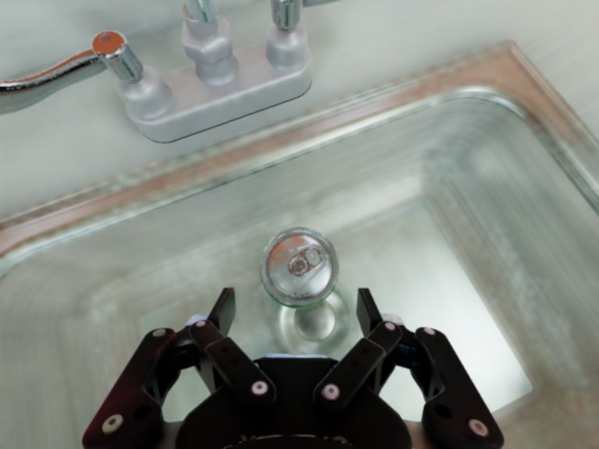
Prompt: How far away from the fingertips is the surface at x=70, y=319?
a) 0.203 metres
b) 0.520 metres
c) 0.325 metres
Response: a)

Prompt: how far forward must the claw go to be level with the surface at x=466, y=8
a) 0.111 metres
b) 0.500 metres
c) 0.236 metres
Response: a)

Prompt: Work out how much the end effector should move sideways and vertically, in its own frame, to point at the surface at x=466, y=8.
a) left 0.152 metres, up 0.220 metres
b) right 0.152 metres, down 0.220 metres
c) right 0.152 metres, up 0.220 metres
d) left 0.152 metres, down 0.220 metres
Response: c)

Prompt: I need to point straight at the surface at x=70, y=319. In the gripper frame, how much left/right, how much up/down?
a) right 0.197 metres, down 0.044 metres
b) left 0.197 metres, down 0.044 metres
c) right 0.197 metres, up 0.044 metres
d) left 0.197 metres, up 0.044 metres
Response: b)

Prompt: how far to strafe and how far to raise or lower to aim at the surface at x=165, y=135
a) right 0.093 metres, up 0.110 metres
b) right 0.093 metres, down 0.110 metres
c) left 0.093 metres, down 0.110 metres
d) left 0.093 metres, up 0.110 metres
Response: d)

